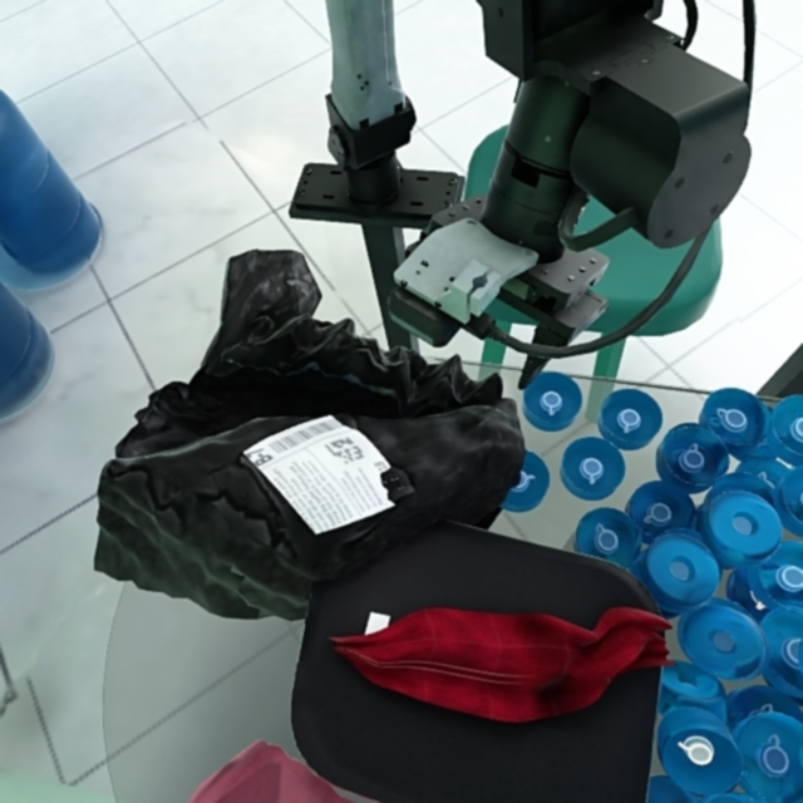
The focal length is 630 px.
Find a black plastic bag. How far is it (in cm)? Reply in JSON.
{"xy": [315, 412], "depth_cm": 65.5}
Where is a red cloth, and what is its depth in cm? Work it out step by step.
Pixel: (477, 651)
Opposite edges: (355, 666), (677, 664)
Size in the image = sqrt((677 - 355)^2 + (666 - 664)^2) = 322 px
Actual size ≈ 22.1 cm
Depth = focal length * actual size / size in the image = 630 * 22.1 / 322 = 43.2 cm
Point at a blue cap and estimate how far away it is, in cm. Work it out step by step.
Pixel: (542, 403)
Opposite edges: (521, 401), (581, 401)
Size in the image = 581 - 521 = 60 px
Actual size ≈ 5.9 cm
Depth = focal length * actual size / size in the image = 630 * 5.9 / 60 = 62.0 cm
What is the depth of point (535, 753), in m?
0.427
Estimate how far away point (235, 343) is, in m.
0.623
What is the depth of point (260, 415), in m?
0.660
